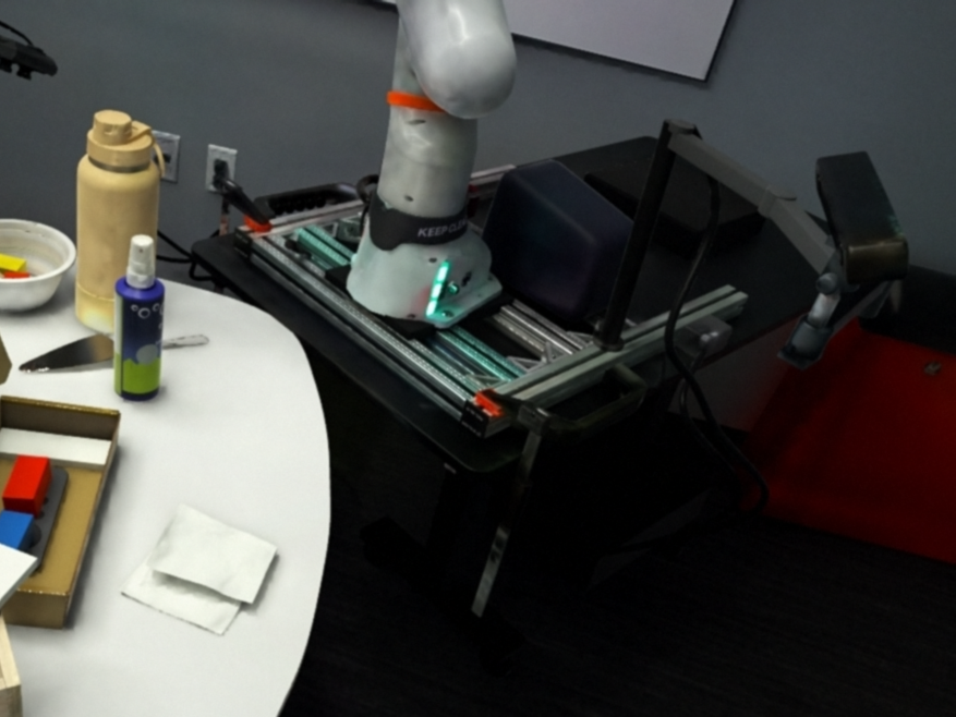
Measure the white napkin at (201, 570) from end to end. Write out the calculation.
Actual size ≈ 10.3 cm
Endpoints: (153, 548), (256, 595)
Apparent size = √((256 - 153)² + (595 - 548)²) = 113 px
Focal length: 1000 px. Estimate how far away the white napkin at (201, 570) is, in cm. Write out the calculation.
Depth = focal length × actual size / apparent size = 1000 × 10.3 / 113 = 91.2 cm
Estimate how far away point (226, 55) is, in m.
2.253
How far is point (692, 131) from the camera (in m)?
1.157
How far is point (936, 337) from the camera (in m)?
2.085
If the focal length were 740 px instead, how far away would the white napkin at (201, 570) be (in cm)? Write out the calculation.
Depth = focal length × actual size / apparent size = 740 × 10.3 / 113 = 67.5 cm
